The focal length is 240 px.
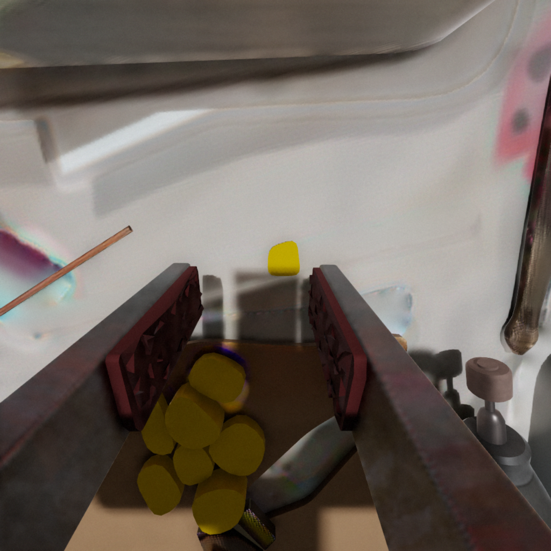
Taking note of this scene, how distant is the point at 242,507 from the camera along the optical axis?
110mm

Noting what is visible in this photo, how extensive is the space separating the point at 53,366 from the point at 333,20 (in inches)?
4.20

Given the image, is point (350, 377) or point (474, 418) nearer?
point (350, 377)

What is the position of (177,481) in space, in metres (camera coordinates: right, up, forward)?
(-0.047, -0.099, 0.114)

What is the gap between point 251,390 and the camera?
0.110 metres

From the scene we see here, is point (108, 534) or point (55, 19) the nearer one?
point (55, 19)

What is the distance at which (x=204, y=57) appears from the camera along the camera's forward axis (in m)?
0.085

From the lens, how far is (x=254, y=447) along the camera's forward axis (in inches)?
4.32

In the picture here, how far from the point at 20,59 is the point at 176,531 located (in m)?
0.216

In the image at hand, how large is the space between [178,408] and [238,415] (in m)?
0.028

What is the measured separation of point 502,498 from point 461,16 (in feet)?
0.382

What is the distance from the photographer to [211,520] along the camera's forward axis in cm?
11.1

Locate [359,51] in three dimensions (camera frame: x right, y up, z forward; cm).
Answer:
(3.0, 8.1, 8.5)

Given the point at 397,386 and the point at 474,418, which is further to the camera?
the point at 474,418

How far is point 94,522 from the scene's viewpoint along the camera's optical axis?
12.3cm

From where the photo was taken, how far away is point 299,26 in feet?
0.235

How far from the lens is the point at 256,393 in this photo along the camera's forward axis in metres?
0.110
